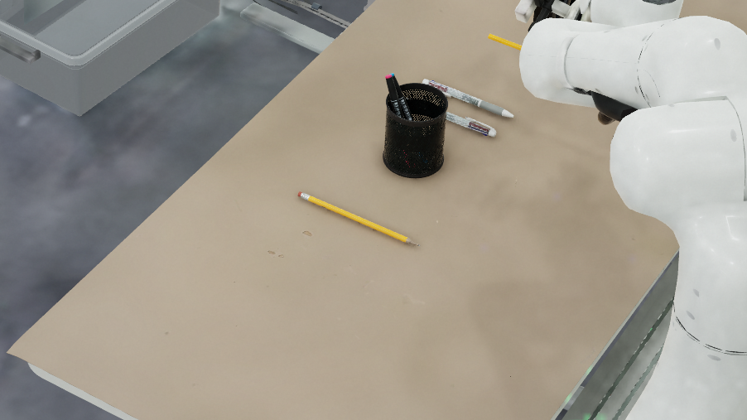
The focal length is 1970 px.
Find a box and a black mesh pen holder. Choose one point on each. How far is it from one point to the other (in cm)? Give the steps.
Box: at (97, 39), depth ≈ 431.1 cm
Black mesh pen holder: at (421, 143), depth ≈ 259.4 cm
Gap across the image ≈ 64.4 cm
Depth gap = 431.1 - 259.4 = 171.7 cm
Distance = √(gap across the image² + depth gap²) = √(64.4² + 171.7²) = 183.4 cm
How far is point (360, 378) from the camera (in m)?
2.346
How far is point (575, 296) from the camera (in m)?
2.462
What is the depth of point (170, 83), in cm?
420.3
